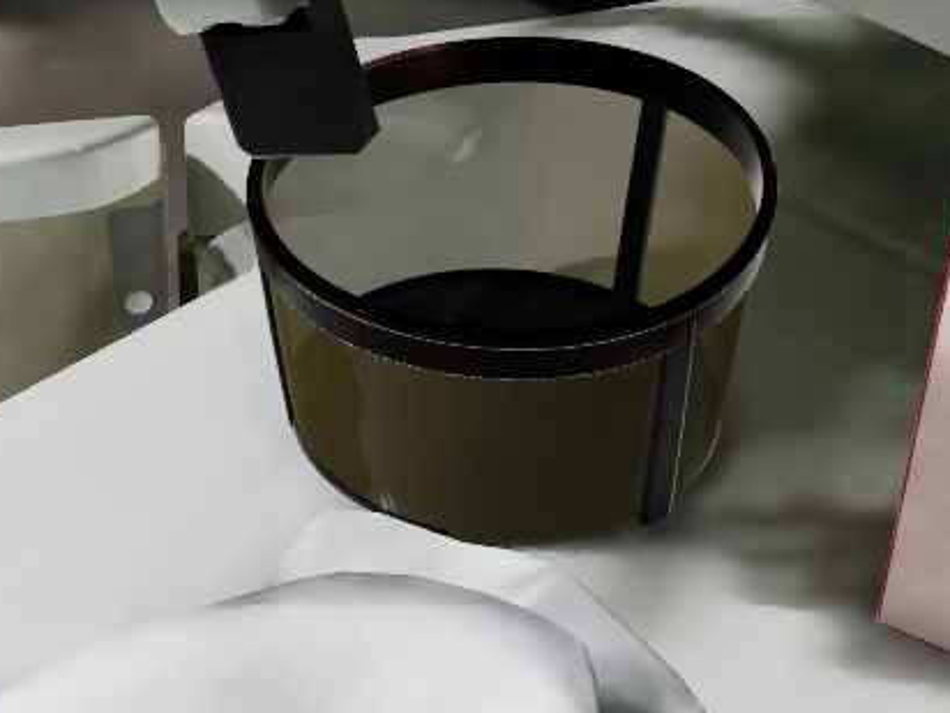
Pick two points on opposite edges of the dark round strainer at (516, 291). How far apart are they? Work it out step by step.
True size: about 8.0 cm
Edge pixels: (263, 291), (747, 291)
Size in pixels = 747 - 263 = 484 px
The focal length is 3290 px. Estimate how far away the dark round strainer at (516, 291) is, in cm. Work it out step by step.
Depth = focal length * true size / size in pixels = 3290 * 8.0 / 484 = 54.4 cm
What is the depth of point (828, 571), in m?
0.546
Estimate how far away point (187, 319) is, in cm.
60.1
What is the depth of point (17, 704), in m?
0.387
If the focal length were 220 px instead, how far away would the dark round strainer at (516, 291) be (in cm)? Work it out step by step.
Depth = focal length * true size / size in pixels = 220 * 8.0 / 484 = 3.6 cm
